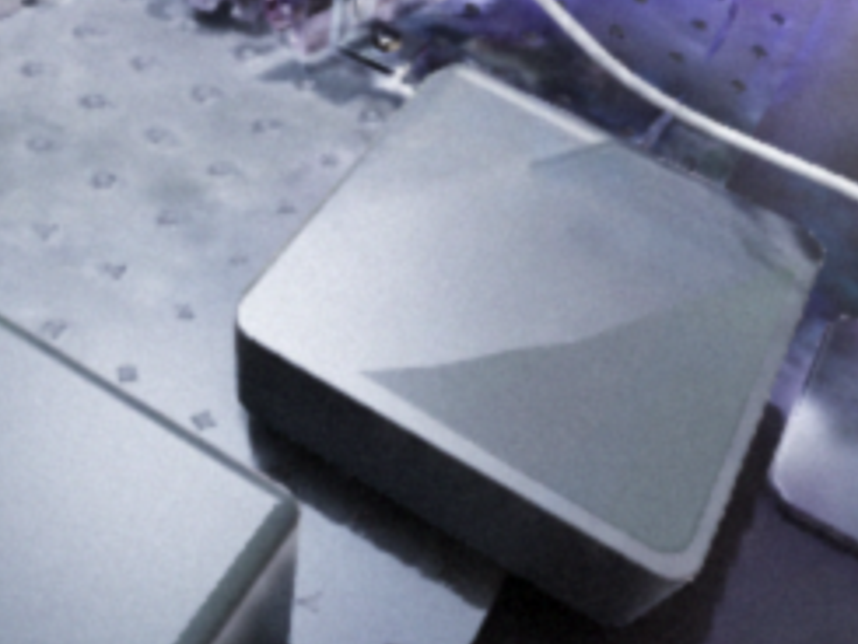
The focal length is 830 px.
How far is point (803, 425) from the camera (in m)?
0.247
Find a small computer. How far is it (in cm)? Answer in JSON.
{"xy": [414, 327], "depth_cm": 19.4}
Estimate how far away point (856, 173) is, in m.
0.314
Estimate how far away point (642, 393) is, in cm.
19.2
